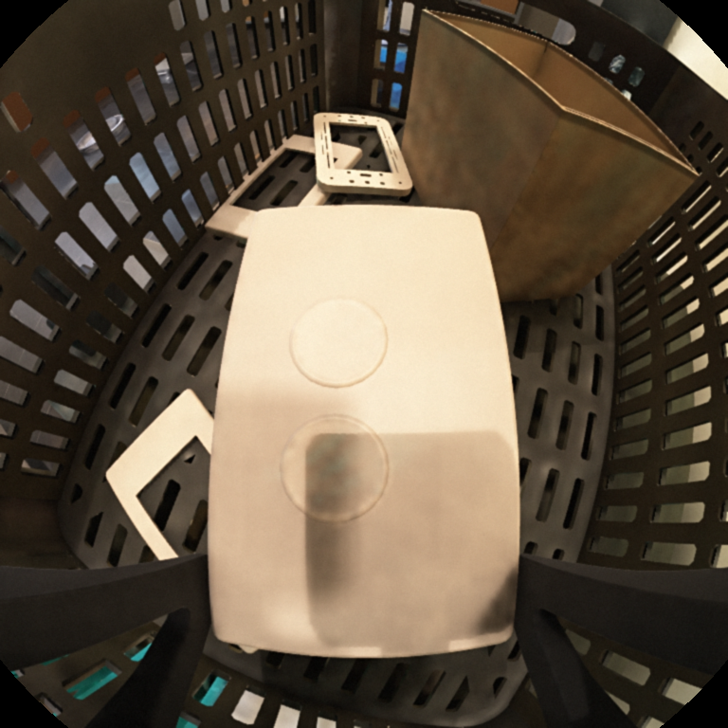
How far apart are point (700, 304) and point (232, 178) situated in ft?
0.98

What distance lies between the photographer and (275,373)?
0.07m

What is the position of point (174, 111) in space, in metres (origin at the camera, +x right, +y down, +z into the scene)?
(-0.099, -0.132, 0.111)

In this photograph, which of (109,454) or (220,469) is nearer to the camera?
(220,469)

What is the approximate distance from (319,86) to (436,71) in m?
0.14

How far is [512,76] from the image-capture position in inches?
2.98

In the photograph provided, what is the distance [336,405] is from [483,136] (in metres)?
0.13

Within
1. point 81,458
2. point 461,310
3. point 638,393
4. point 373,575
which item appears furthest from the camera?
point 638,393

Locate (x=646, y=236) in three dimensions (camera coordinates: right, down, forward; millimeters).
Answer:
(208, -94, 160)

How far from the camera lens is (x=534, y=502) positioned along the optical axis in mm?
144

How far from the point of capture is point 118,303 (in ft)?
1.75

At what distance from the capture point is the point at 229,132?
6.43 inches

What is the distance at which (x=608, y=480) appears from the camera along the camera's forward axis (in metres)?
0.14

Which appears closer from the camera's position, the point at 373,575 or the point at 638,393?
the point at 373,575

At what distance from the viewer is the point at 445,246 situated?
0.08m

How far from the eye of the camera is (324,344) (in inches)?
2.91

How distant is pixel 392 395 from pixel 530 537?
13.5 cm
